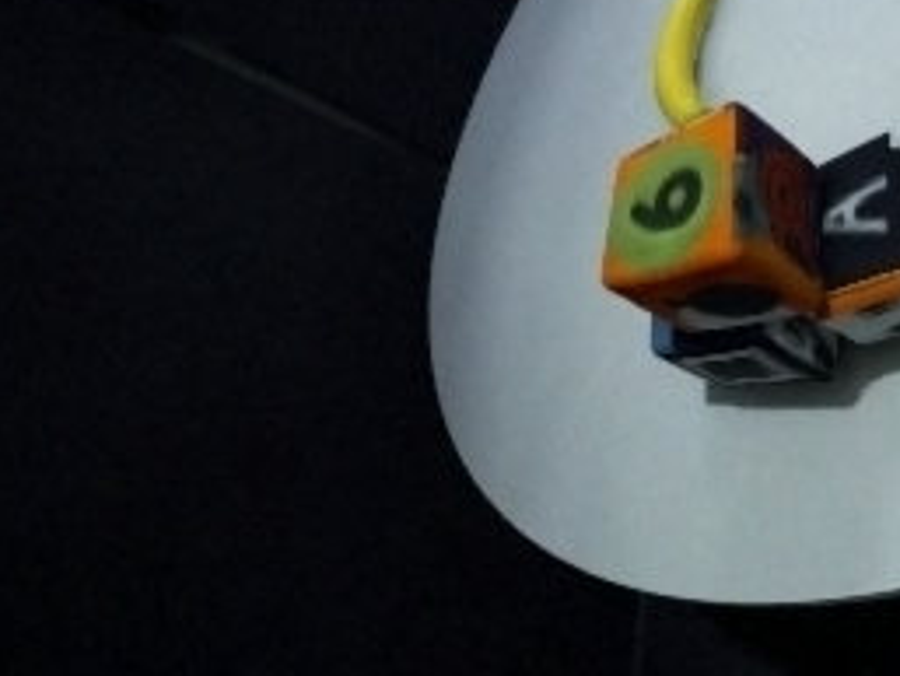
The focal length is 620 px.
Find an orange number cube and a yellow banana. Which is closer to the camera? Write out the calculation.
Orange number cube: pixel (705, 257), depth ≈ 25.7 cm
Yellow banana: pixel (674, 43), depth ≈ 54.5 cm
Compare the depths: 25.7 < 54.5
Closer to the camera: orange number cube
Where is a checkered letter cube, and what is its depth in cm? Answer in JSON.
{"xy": [877, 274], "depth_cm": 27.7}
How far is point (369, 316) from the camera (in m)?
1.057
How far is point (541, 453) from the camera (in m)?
0.562
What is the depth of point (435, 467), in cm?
108.3
